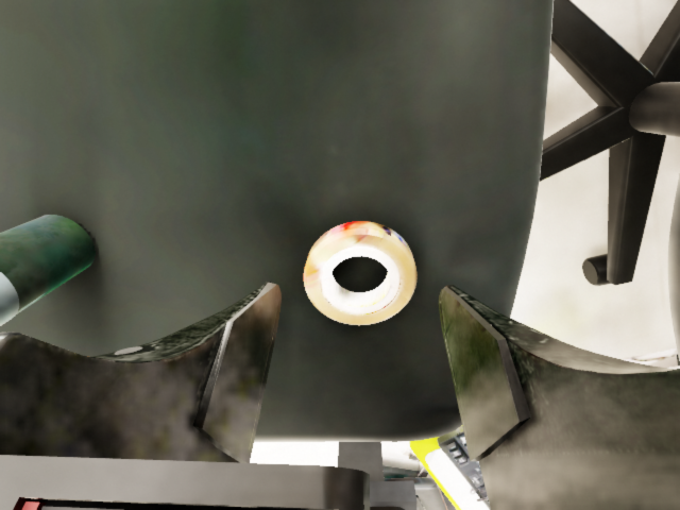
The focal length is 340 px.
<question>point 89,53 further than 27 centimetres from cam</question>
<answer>No</answer>
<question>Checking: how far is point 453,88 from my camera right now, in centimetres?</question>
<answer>That's 12.4 centimetres.</answer>
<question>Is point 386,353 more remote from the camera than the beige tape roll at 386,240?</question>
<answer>Yes</answer>
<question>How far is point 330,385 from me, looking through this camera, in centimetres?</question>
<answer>I'd estimate 19.9 centimetres.</answer>
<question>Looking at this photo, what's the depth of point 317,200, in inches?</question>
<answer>Somewhere near 6.0 inches.</answer>
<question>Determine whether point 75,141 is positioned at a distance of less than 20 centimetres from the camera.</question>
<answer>Yes</answer>
